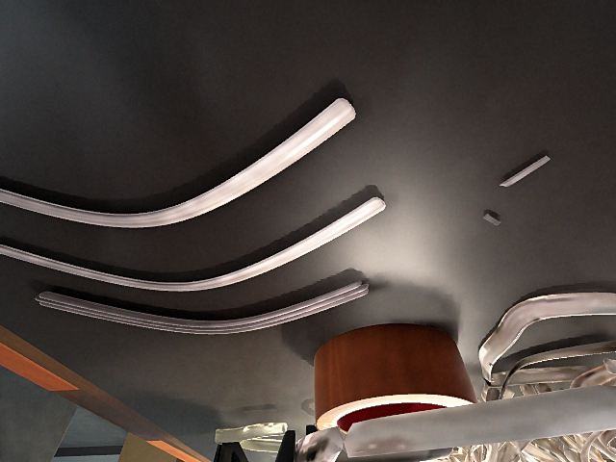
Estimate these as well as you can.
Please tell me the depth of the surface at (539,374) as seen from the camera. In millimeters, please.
The depth is 231 millimeters.

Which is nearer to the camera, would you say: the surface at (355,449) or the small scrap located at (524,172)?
It looks like the surface at (355,449) is nearer.

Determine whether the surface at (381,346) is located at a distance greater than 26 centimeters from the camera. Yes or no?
No

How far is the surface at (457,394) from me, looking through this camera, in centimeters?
16.3 centimeters from the camera.

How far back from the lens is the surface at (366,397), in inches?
The surface at (366,397) sits about 6.4 inches away.

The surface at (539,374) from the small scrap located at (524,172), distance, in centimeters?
They're about 20.2 centimeters apart.

